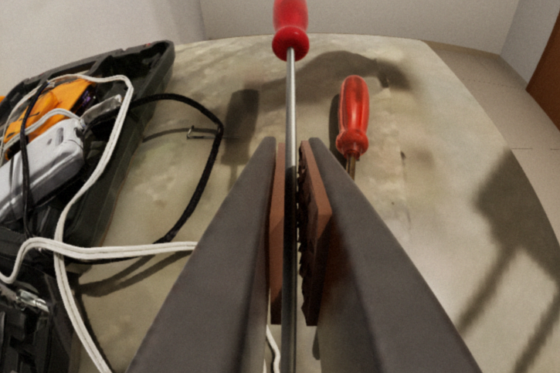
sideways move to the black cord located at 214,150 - left: 5.8 cm
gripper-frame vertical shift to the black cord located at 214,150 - down: 2.3 cm
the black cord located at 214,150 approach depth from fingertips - 12.5 cm
